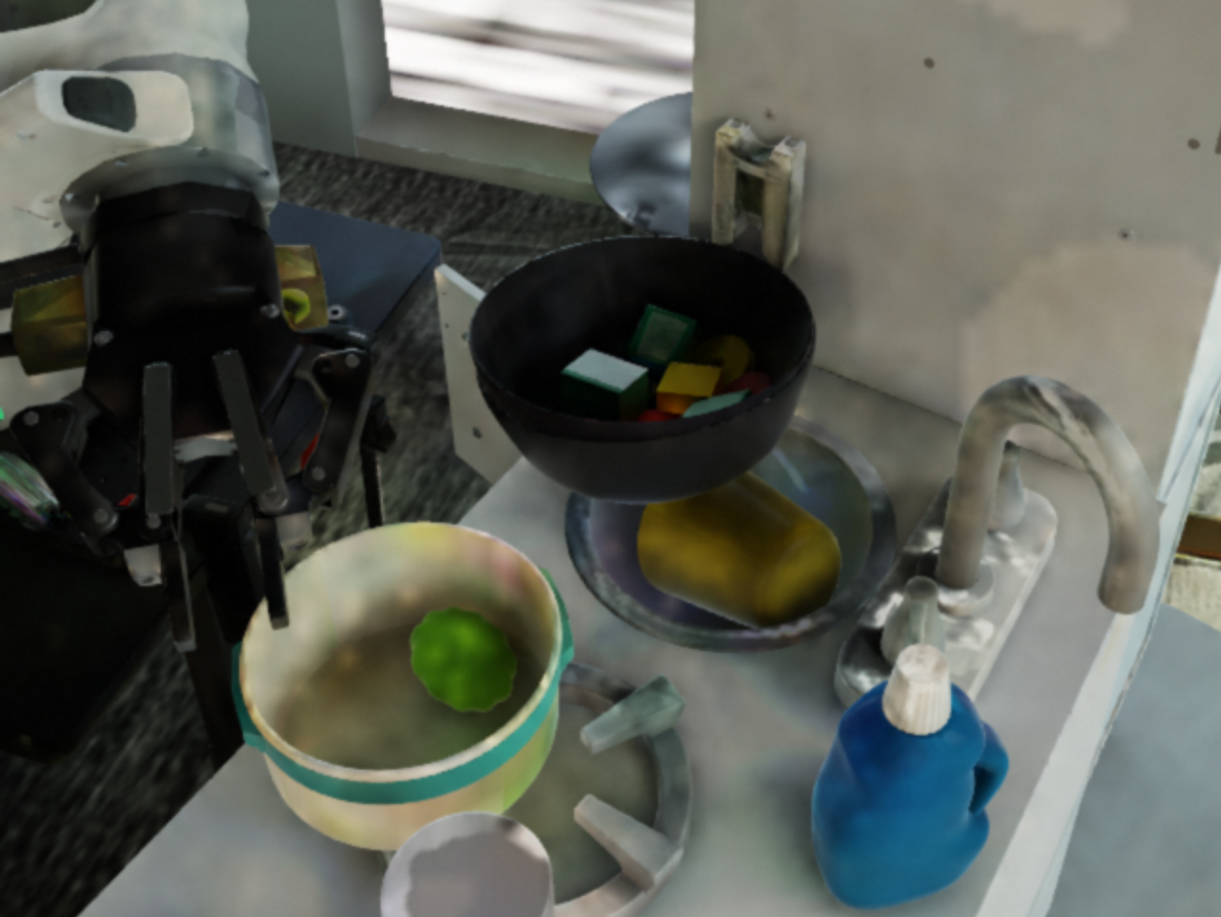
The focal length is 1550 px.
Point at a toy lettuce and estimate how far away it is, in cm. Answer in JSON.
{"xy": [464, 676], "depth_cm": 62.9}
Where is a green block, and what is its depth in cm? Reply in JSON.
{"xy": [666, 345], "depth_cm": 82.2}
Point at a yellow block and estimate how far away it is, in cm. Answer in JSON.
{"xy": [680, 387], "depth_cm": 79.5}
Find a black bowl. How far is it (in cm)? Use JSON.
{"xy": [697, 471], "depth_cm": 72.8}
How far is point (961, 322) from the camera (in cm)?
80.6
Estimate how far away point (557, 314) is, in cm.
83.8
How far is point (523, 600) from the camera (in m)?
0.65
